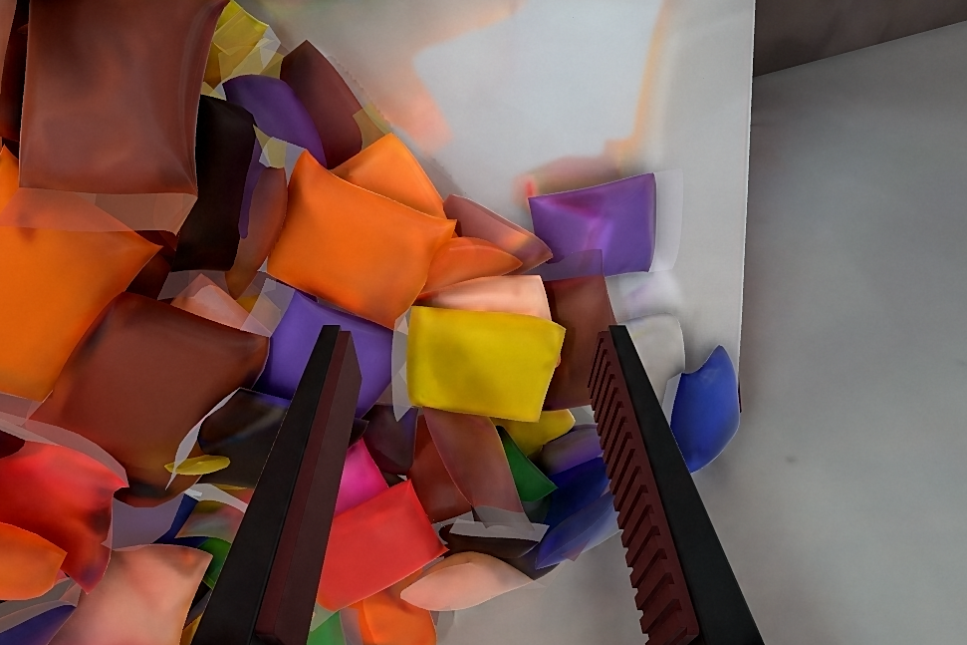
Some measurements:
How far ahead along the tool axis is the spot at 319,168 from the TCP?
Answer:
5.2 centimetres
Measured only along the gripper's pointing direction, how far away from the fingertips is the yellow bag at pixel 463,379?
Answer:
2.8 centimetres
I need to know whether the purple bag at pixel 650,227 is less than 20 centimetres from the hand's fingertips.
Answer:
yes
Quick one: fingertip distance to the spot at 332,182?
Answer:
7.4 centimetres
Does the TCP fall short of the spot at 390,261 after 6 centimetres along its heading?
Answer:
no
